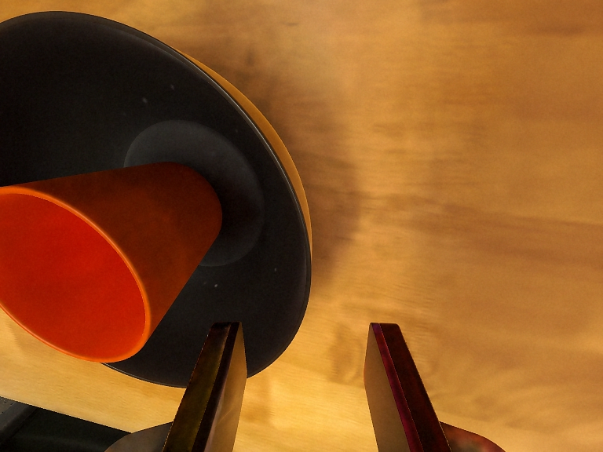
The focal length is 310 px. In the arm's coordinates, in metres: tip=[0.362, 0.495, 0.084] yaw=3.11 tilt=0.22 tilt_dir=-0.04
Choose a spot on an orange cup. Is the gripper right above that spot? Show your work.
Orange cup: pixel (112, 241)
Where the gripper would land: (343, 209)
Gap right in the image ≈ -0.066 m
Gap up in the image ≈ 0.019 m (as if seen from straight overhead; perspective puts the point's pixel below the landing spot)
Image right, in the arm's axes = (cos(yaw), sin(yaw)) = (cos(3.11), sin(3.11)) = (-1.000, 0.032)
Image up, in the arm's axes = (-sin(yaw), cos(yaw)) = (-0.032, -1.000)
Move = gap right × image right + gap up × image up = -0.066 × (-1.000, 0.032) + 0.019 × (-0.032, -1.000) = (0.065, -0.021) m
New position = tip + move = (0.362, 0.495) + (0.065, -0.021) = (0.427, 0.474) m
Length of the move = √(0.065² + (-0.021)²) = 0.068 m
Lined up (within 0.02 m)? 0.068 ≥ 0.02, so no
